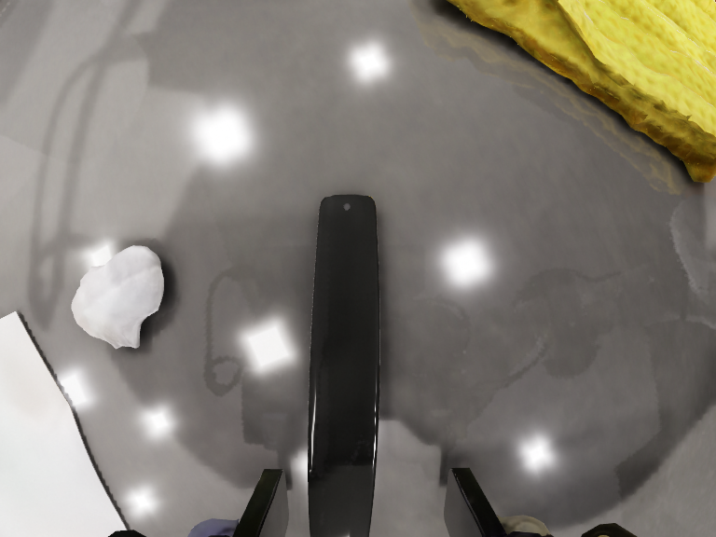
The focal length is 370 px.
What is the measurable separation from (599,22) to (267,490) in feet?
0.675

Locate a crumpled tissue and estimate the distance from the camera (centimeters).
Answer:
[123, 300], 10.1 centimeters

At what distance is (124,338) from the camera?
0.339 ft

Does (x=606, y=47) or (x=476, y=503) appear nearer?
(x=476, y=503)

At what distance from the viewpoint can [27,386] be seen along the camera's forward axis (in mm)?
109

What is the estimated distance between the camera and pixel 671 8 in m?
0.105

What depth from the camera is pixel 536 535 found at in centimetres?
6.1

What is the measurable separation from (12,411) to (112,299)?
0.320 feet

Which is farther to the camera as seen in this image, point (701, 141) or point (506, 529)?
point (701, 141)

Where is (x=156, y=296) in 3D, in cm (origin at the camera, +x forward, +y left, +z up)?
(10.6, 6.4, -0.9)

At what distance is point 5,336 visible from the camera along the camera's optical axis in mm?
109

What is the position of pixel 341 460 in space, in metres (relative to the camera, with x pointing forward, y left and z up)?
(0.099, 0.005, -0.056)

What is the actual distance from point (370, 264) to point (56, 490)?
6.91 inches

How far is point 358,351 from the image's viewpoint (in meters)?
0.107

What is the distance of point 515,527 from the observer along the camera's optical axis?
0.233ft

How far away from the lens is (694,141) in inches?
4.25

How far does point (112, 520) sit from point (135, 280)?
0.363 ft

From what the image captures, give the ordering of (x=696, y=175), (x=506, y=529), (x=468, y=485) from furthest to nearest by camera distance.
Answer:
1. (x=696, y=175)
2. (x=468, y=485)
3. (x=506, y=529)
